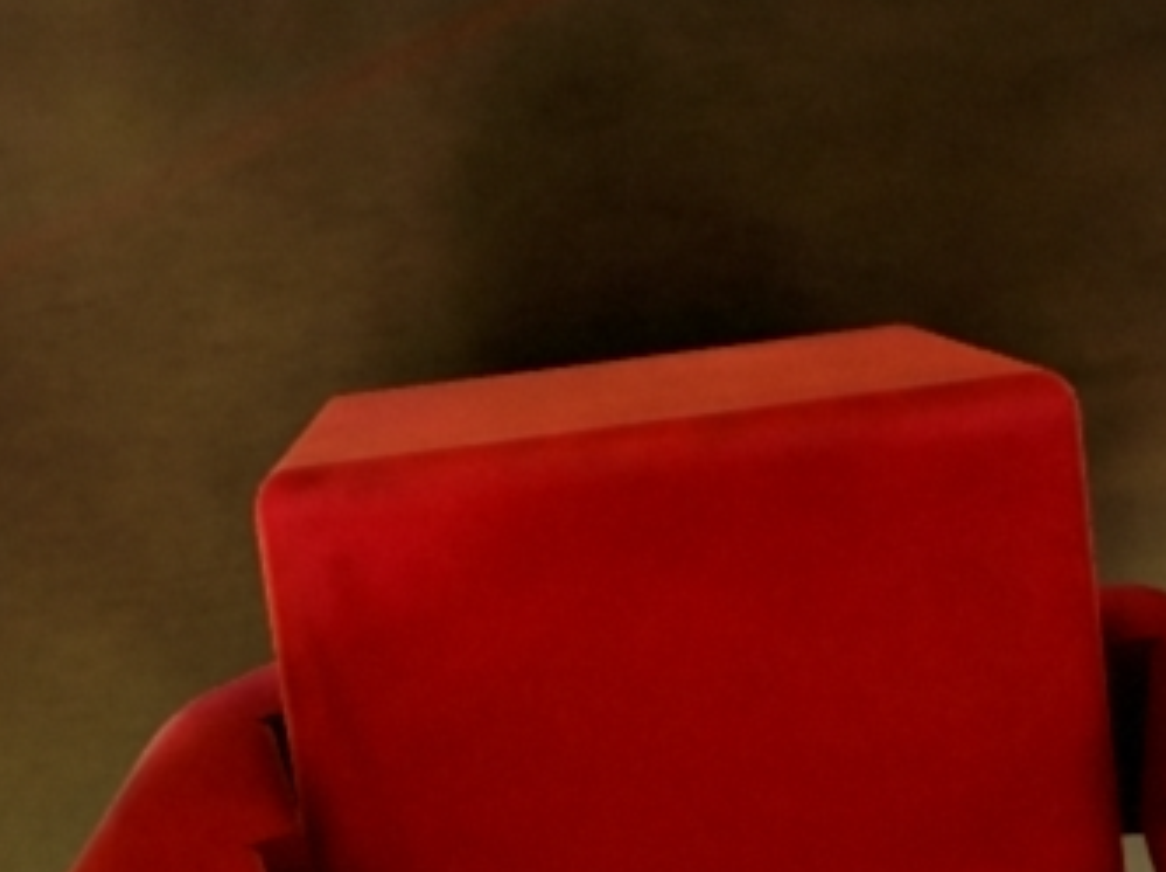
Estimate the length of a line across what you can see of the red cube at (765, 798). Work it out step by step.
True size ≈ 3.5 cm
Edges: (312, 863), (1112, 749)
Size in the image = √((1112 − 312)² + (863 − 749)²) = 808 px
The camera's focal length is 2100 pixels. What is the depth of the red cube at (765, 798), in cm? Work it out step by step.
Depth = focal length × true size / size in the image = 2100 × 3.5 / 808 = 9.1 cm
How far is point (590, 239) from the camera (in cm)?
13.8
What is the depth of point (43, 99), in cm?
14.1
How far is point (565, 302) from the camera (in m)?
0.140
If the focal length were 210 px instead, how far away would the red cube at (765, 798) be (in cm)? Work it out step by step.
Depth = focal length × true size / size in the image = 210 × 3.5 / 808 = 0.9 cm
